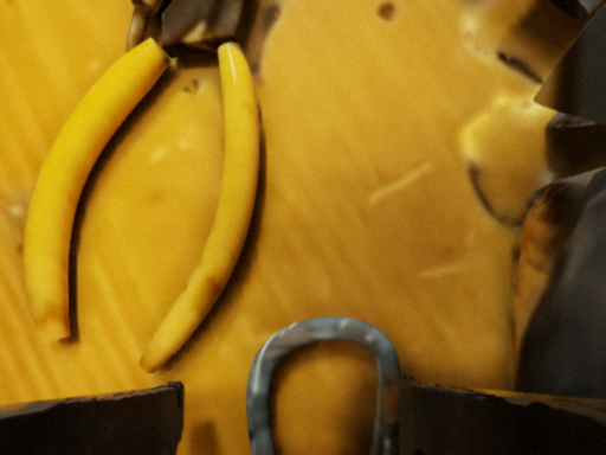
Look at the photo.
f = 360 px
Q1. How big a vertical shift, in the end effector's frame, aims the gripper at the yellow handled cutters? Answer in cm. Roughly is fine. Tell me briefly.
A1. Nudge it 5 cm up.

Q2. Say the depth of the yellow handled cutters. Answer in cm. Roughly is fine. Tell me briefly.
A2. Estimated at 8 cm.

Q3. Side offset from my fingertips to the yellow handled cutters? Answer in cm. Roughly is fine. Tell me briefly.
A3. It comes to 5 cm left.

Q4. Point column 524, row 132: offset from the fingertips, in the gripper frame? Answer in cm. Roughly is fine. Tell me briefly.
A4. You'd move 5 cm right, 6 cm up and 2 cm forward.

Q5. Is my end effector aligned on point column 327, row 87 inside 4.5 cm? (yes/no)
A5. No

